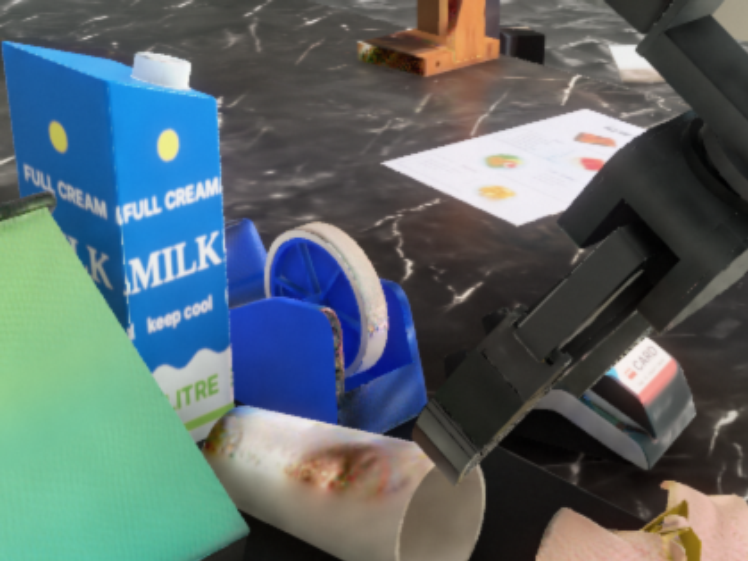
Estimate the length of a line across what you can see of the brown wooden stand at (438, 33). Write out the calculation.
True size ≈ 16.3 cm
Edges: (358, 54), (485, 22)
Apparent size = √((485 - 358)² + (54 - 22)²) = 131 px
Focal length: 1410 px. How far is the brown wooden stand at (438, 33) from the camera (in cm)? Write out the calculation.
Depth = focal length · true size / apparent size = 1410 · 16.3 / 131 = 175.4 cm
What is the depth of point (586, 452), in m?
0.924
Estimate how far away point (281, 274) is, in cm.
78.8
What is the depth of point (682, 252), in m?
0.469
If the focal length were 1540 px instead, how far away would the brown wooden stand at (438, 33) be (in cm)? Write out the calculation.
Depth = focal length · true size / apparent size = 1540 · 16.3 / 131 = 191.6 cm
